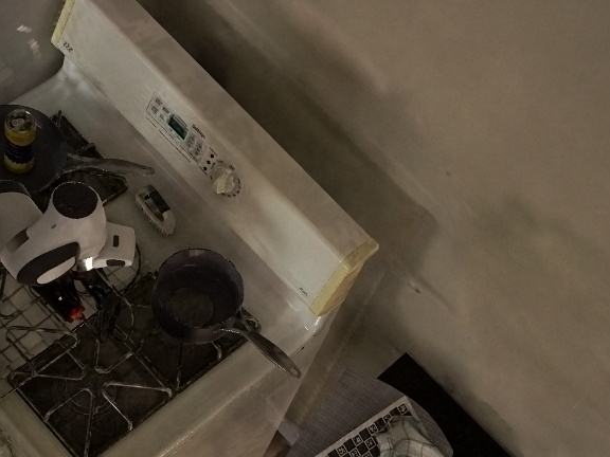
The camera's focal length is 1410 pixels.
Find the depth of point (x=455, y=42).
7.5 ft

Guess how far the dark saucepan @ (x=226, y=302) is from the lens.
8.7 ft

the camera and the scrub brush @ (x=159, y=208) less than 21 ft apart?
yes

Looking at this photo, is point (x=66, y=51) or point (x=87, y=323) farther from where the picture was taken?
point (x=66, y=51)

